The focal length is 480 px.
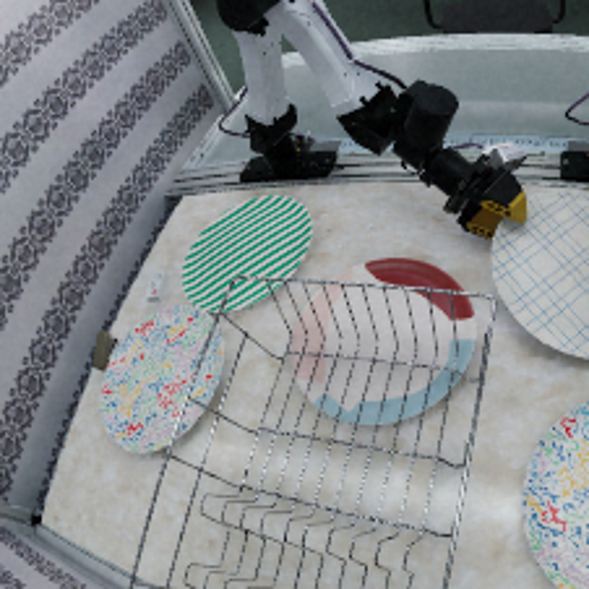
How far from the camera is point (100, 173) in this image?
0.90 m

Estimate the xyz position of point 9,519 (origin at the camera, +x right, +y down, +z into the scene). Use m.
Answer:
(-0.524, 0.352, 0.669)

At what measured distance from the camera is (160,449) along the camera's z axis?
0.65 metres

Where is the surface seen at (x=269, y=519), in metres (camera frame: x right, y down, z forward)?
(-0.042, 0.270, 0.537)

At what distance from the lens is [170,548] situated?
1.867 feet

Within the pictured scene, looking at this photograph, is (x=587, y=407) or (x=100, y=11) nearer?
(x=587, y=407)

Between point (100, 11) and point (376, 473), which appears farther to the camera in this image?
point (100, 11)

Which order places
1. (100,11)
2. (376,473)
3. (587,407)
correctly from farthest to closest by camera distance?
(100,11) > (376,473) > (587,407)

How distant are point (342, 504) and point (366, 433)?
0.09m

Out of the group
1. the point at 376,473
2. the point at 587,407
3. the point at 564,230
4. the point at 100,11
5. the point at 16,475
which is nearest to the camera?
the point at 587,407

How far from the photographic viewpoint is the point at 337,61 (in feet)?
1.87

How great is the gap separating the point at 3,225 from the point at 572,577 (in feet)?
3.12

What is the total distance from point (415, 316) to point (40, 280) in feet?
2.18

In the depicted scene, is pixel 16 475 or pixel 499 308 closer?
pixel 499 308

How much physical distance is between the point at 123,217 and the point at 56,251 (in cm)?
18.3

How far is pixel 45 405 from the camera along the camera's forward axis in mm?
806

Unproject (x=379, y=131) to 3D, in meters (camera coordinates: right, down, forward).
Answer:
(0.104, -0.221, 0.610)

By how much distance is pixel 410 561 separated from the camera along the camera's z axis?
1.453ft

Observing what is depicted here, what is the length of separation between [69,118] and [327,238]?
0.56 m

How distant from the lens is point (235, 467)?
597 millimetres

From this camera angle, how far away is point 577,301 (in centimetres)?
50.9

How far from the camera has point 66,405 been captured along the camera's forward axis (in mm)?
849

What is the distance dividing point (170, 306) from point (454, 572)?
62.0 cm
